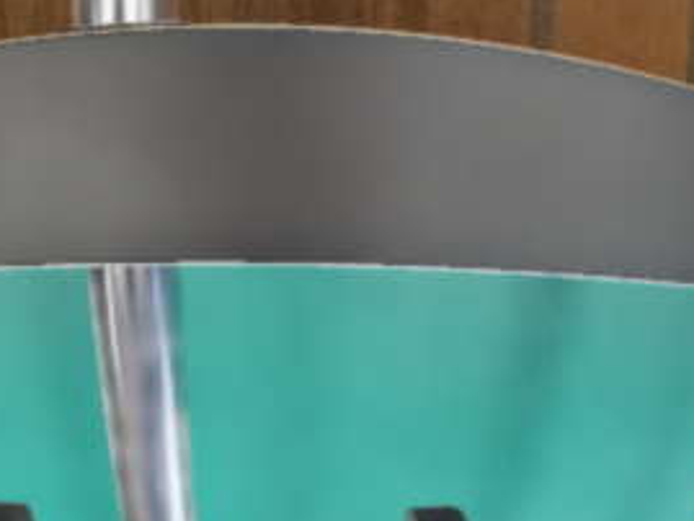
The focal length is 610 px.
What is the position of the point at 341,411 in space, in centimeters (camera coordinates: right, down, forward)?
(-0.1, 5.0, 19.9)

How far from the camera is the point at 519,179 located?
6.6 centimetres

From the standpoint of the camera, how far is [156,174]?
0.061m

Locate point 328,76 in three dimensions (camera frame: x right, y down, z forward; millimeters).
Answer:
(-2, -19, 60)

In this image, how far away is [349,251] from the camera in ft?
0.218

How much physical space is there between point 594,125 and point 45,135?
6.0cm

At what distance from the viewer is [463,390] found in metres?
0.202

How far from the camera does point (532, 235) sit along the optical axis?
69 millimetres

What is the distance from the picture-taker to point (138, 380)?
0.310ft

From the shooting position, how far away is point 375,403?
19.9 centimetres

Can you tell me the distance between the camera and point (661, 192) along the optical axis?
6.9 centimetres

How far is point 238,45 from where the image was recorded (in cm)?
5.8

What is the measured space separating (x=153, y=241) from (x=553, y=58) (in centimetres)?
4.8

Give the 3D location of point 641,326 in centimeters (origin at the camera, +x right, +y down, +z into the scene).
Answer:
(10.8, 2.0, 20.4)
